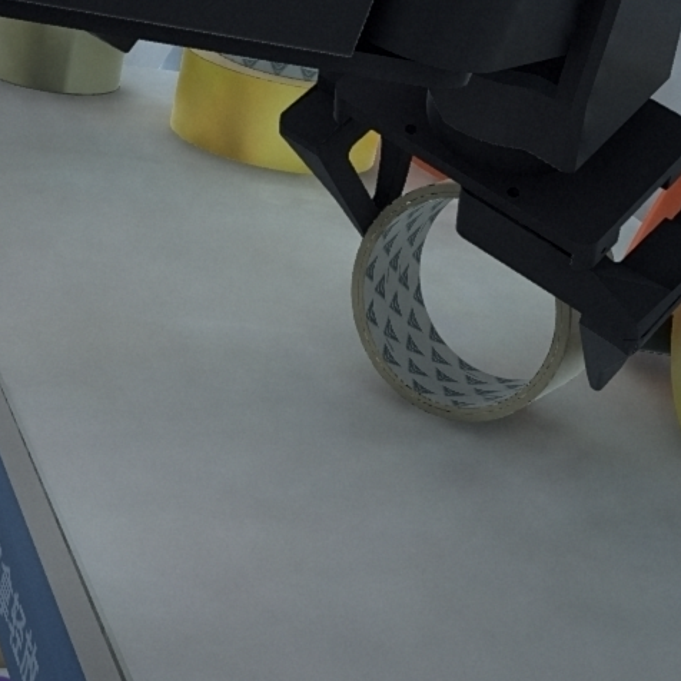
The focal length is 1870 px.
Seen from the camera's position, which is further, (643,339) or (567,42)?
(643,339)

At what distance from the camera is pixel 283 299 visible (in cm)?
76.5

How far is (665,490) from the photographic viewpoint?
0.66 m

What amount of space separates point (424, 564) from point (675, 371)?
0.20 meters

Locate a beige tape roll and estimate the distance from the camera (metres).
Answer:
(381, 295), 0.696 metres

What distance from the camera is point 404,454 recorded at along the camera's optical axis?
64.1 cm

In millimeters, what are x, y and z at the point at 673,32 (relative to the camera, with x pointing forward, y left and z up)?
(553, -99, 92)

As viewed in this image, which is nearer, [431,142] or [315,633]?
[315,633]

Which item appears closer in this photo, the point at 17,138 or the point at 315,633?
the point at 315,633

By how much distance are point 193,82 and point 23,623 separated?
49.7cm

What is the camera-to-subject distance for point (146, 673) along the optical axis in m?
0.48

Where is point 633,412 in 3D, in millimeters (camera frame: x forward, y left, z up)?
(725, -113, -28)

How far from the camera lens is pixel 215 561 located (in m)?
0.54

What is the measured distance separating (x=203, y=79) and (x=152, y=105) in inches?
3.13

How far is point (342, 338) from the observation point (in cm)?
73.6

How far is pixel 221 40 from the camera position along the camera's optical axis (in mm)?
448

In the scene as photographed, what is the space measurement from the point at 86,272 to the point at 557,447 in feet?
0.67

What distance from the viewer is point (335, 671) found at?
49.6cm
